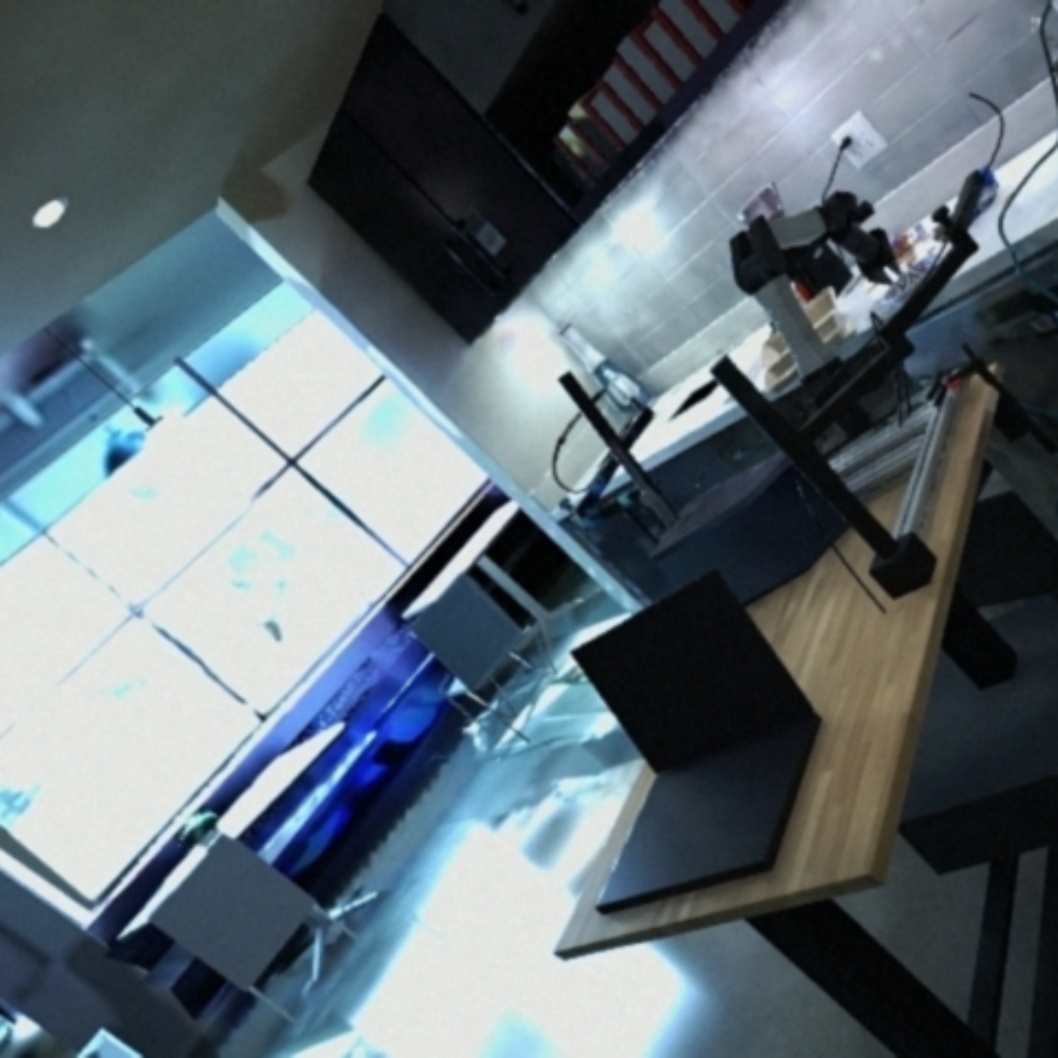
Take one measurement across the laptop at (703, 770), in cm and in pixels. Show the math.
Actual span ≈ 39.5 cm
Edge pixels: (686, 584), (715, 885)
Apparent span = √((715 − 686)² + (885 − 584)²) = 302 px
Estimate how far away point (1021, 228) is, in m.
1.912
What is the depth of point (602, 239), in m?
3.350
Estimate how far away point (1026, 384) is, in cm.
206.9
